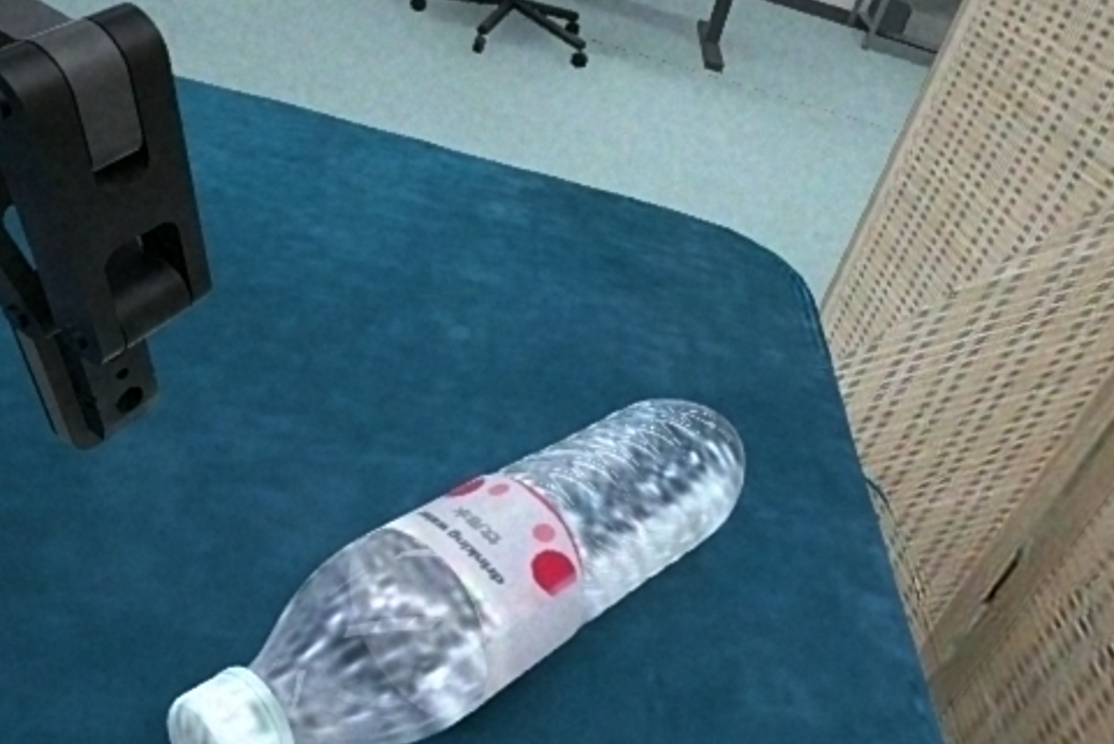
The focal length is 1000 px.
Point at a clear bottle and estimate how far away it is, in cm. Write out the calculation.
Pixel: (603, 499)
Opposite edges: (457, 489), (548, 653)
Span in the image = √((548 − 457)² + (653 − 489)²) = 188 px
True span ≈ 5.9 cm
Depth = focal length × true span / span in the image = 1000 × 5.9 / 188 = 31.4 cm
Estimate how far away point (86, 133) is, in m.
0.148
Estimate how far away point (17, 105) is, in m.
0.139
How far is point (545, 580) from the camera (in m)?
0.308
